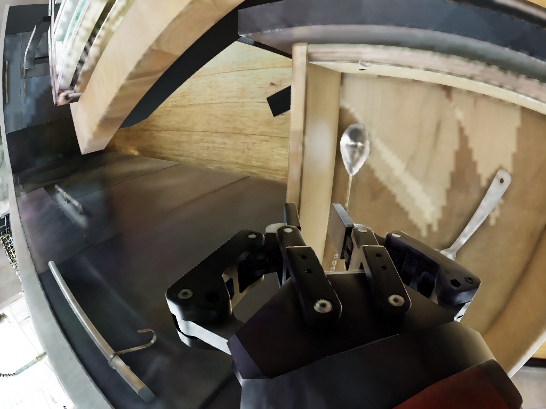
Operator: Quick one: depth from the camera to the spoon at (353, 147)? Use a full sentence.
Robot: Along the camera's viewing axis, the spoon at (353, 147) is 22.2cm out.
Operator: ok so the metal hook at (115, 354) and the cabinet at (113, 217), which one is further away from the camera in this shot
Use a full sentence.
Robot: Seen from the camera, of the metal hook at (115, 354) and the cabinet at (113, 217) the further one is the cabinet.
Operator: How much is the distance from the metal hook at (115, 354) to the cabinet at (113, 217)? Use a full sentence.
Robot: As the crow flies, the metal hook at (115, 354) to the cabinet at (113, 217) is 48.6cm.
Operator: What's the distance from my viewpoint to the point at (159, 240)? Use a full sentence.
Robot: The estimated depth of the point at (159, 240) from the camera is 48.3cm.
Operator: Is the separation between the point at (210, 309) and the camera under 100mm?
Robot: yes
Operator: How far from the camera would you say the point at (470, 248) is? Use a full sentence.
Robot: In camera coordinates, the point at (470, 248) has a depth of 19.1cm.
